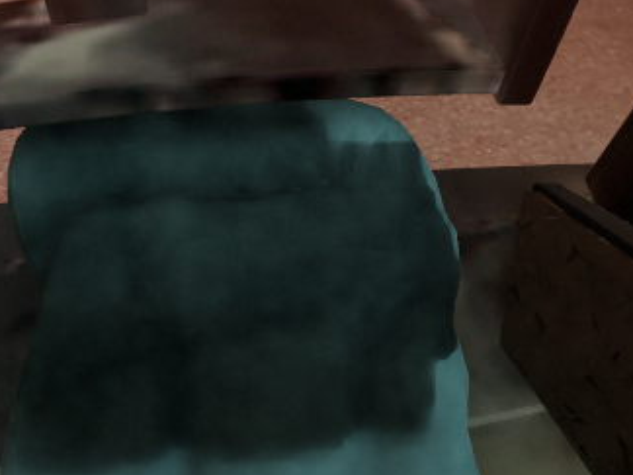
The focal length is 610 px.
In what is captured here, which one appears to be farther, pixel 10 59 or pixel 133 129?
pixel 133 129

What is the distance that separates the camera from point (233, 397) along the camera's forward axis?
0.264 ft

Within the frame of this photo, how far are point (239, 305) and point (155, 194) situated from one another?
22 mm

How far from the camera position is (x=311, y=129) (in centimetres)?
9.6

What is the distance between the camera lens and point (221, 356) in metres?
0.081

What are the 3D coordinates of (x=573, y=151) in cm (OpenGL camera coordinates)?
(62.7, 20.7, -140.0)

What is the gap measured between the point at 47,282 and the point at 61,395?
16 millimetres

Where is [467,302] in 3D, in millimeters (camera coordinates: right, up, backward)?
(30, -12, -117)

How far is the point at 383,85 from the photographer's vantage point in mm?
76

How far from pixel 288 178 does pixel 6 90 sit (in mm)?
44

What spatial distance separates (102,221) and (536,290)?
0.200 feet

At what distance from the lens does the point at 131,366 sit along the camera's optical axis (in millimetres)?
80

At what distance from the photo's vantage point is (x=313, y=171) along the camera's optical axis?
0.313 feet

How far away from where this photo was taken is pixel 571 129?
1.438 meters

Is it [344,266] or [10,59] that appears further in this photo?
[344,266]

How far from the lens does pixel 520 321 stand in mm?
84
